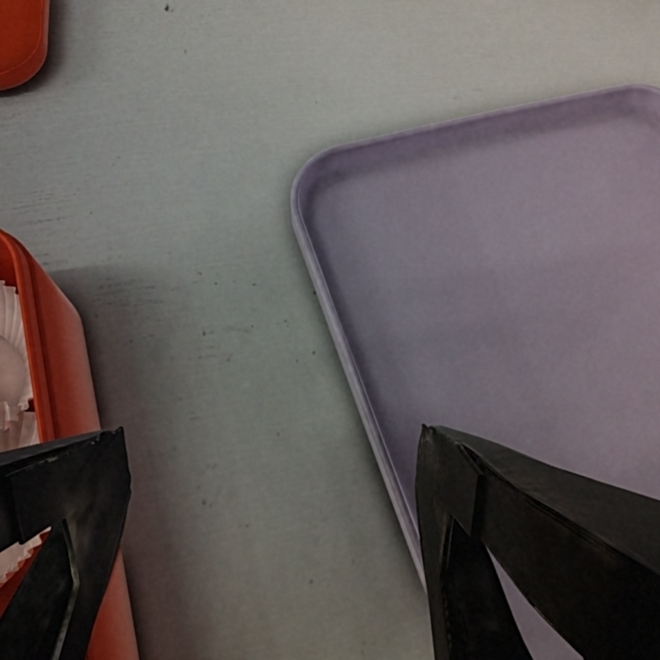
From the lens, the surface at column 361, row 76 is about 0.283 m away.
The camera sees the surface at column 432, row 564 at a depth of 0.085 m.
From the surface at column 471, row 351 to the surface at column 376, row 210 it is 0.078 m.
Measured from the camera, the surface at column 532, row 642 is 0.202 m away.
